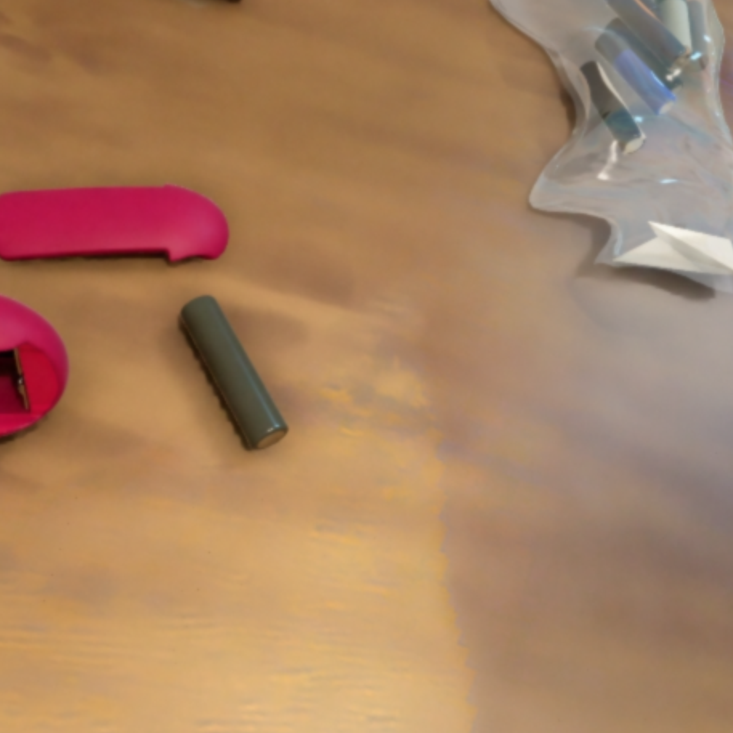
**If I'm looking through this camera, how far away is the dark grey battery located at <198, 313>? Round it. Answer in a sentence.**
In this image, the depth of the dark grey battery located at <198, 313> is roughly 20 cm.

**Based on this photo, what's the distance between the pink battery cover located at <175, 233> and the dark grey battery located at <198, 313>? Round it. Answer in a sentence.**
Between the pink battery cover located at <175, 233> and the dark grey battery located at <198, 313>, the distance is 3 cm.

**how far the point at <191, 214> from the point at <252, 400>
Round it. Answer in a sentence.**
Measured in 3D, the distance from the point at <191, 214> to the point at <252, 400> is 6 cm.

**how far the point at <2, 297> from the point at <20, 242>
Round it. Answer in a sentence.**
As the crow flies, the point at <2, 297> to the point at <20, 242> is 5 cm.

